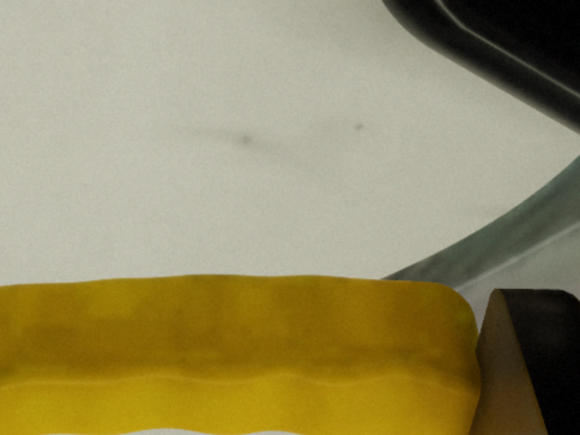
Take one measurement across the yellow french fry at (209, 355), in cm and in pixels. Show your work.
True size ~ 1.5 cm
Edge pixels: (208, 273), (211, 434)
Size in pixels = sqrt((211 - 208)**2 + (434 - 273)**2) = 161 px
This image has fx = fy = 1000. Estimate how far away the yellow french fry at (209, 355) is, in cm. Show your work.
Depth = focal length * true size / size in pixels = 1000 * 1.5 / 161 = 9.3 cm
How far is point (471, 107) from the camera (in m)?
0.223
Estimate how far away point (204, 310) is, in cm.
9.5
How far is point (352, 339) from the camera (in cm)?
9.2
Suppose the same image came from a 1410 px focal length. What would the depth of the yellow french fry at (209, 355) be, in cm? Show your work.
Depth = focal length * true size / size in pixels = 1410 * 1.5 / 161 = 13.1 cm
